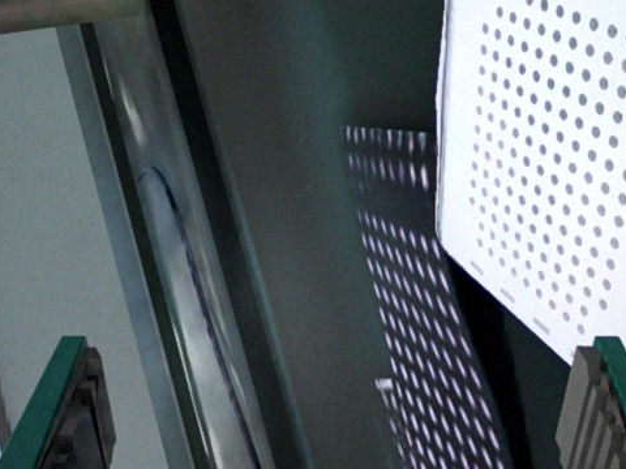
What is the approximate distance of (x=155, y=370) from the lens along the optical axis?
1672 millimetres

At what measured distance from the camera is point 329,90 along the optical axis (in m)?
0.416

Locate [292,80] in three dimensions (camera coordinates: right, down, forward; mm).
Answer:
(-12, -90, 465)

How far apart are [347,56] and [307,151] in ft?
0.315

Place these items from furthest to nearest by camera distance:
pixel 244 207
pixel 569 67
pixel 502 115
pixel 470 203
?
pixel 244 207 → pixel 470 203 → pixel 502 115 → pixel 569 67

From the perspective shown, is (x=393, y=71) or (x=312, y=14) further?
(x=312, y=14)

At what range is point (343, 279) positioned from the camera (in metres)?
0.462

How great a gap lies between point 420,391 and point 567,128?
202 mm

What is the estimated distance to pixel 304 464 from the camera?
65.3 centimetres

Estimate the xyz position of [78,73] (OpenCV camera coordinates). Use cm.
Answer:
(-51.0, -35.1, 174.0)

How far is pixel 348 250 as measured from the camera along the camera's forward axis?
0.443m

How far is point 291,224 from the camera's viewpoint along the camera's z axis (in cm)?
53.3

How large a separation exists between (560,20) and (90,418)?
14.9 centimetres

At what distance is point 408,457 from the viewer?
42.5 centimetres

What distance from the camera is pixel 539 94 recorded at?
216 millimetres

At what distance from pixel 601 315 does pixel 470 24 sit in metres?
0.095

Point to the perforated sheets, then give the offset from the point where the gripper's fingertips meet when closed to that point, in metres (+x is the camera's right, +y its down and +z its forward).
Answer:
[424,426], offset (0.050, 0.067, 0.248)

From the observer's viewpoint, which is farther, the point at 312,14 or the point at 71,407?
the point at 312,14
